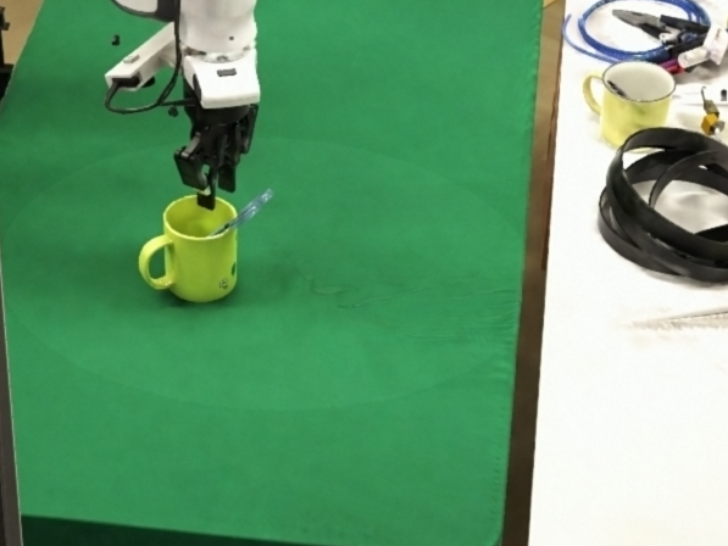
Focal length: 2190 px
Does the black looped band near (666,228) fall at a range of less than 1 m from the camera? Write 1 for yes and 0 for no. 0
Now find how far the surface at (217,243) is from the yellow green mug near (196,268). 0.04 m
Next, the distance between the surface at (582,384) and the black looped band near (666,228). 0.25 m
